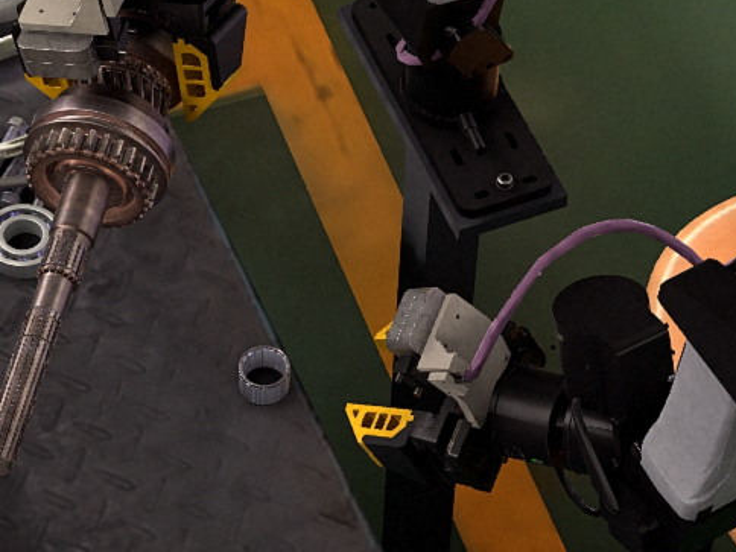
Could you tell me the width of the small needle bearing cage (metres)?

About 0.03 m.

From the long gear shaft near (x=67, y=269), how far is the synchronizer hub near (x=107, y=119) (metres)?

About 0.09 m.

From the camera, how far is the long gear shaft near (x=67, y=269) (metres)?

About 1.70 m.

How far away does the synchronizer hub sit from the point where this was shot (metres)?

About 1.73 m.

